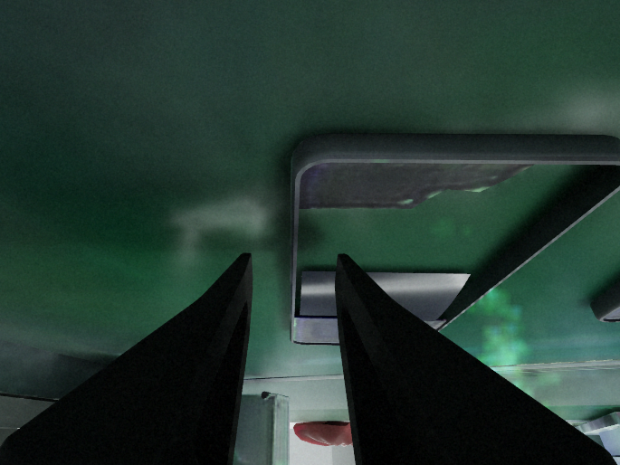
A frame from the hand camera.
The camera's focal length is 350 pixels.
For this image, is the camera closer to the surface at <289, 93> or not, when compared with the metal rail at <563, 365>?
yes
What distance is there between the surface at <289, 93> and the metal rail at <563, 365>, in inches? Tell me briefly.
Roughly 13.1 inches.
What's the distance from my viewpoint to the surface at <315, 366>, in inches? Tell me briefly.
The depth is 12.7 inches.
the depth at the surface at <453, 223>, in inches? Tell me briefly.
4.5 inches or so.
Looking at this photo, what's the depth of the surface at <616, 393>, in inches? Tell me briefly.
It's about 17.5 inches away.
